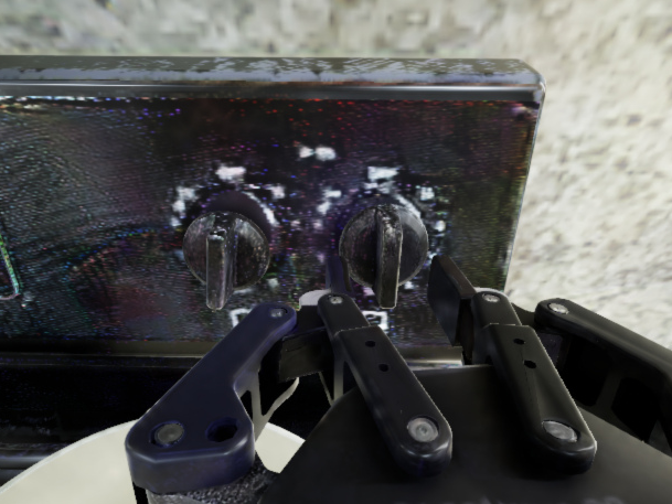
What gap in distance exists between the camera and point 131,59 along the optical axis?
0.193 metres

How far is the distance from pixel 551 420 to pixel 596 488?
0.012 metres

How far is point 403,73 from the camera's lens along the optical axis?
0.587ft

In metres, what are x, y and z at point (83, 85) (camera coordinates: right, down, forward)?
(-0.114, -0.075, 0.176)

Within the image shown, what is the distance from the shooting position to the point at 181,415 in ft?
0.258

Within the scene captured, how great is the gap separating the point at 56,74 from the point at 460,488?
0.721ft

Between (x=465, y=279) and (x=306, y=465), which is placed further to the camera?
(x=465, y=279)

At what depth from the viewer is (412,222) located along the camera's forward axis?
0.592 feet

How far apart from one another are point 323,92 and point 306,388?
229mm

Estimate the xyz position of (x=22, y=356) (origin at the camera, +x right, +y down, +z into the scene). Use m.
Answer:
(-0.236, 0.079, 0.293)

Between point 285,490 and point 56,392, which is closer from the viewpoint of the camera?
point 285,490

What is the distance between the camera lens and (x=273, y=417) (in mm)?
335

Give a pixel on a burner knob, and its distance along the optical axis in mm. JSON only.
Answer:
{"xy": [380, 242], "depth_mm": 175}

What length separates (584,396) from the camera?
119 mm

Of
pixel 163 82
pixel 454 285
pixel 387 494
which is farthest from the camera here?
pixel 163 82

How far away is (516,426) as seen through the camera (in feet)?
0.256

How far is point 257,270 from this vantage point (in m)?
0.197

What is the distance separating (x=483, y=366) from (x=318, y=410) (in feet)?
0.857
